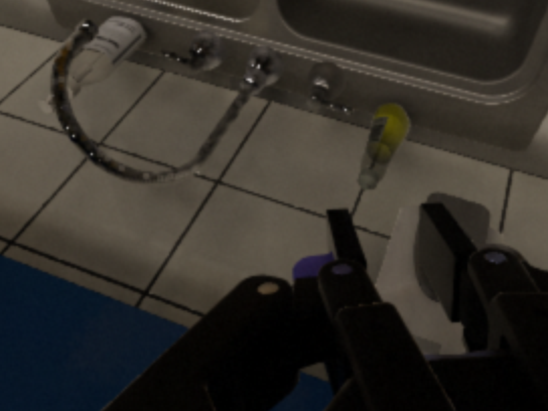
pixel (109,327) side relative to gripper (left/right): left
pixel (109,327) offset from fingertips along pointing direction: 45 millimeters
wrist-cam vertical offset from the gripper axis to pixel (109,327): 65 millimeters down
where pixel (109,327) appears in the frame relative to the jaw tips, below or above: below
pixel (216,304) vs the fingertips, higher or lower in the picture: lower
